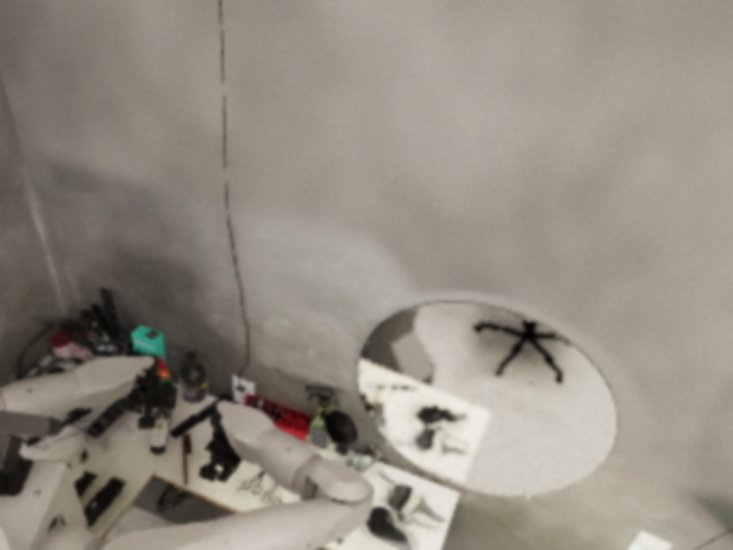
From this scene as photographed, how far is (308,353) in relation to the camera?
1.76 meters

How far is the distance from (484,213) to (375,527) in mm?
946

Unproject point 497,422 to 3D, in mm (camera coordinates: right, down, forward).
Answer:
(351, 394, 1610)

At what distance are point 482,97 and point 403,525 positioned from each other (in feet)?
3.91

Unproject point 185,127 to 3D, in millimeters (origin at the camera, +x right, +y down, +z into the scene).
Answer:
(-401, -331, 1469)

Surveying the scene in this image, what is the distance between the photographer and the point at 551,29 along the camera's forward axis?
1.04 metres

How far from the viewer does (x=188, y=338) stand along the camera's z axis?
193.0cm

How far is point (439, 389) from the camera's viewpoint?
5.355 feet

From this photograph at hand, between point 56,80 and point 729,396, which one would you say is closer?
point 729,396

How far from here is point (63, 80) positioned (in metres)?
1.55

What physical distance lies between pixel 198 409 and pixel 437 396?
0.79 meters

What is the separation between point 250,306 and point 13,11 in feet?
2.77

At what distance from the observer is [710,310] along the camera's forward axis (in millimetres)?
1190

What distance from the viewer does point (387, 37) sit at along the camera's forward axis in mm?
1175

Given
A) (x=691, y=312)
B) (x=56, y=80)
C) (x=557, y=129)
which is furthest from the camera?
(x=56, y=80)

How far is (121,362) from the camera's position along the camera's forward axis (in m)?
1.62

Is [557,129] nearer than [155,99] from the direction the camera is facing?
Yes

